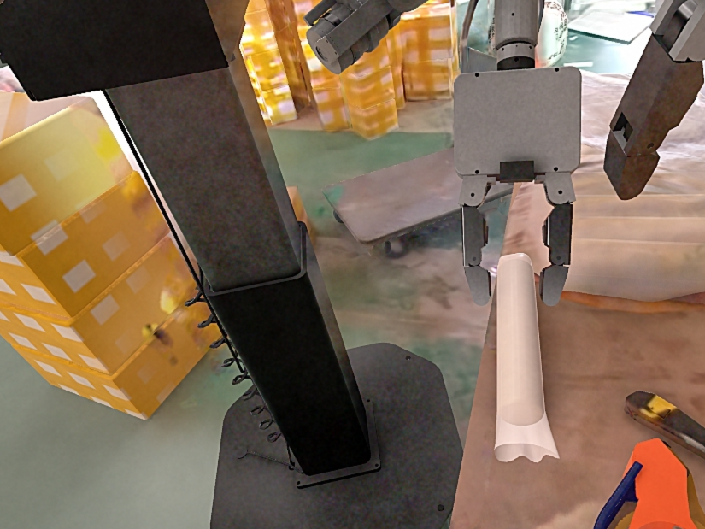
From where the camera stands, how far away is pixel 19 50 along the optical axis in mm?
440

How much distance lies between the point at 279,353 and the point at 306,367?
0.176ft

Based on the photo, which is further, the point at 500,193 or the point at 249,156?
the point at 500,193

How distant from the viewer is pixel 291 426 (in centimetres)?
90.1

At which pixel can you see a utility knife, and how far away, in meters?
[704, 443], 0.450 meters

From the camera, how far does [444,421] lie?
105.2 cm

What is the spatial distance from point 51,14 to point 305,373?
0.559 meters

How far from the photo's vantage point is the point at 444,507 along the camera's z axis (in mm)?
912

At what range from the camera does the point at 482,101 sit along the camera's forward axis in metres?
0.615

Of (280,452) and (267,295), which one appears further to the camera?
(280,452)

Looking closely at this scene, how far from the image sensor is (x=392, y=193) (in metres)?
1.979

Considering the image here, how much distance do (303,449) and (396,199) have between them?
1188 mm

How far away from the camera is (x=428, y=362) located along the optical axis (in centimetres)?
118.5

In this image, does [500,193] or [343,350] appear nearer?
[343,350]

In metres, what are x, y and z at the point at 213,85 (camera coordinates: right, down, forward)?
(-0.138, -0.181, 0.540)

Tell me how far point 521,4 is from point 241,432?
0.995m

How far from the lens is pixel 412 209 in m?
1.866

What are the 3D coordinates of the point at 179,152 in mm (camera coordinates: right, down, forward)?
(-185, -121, 583)
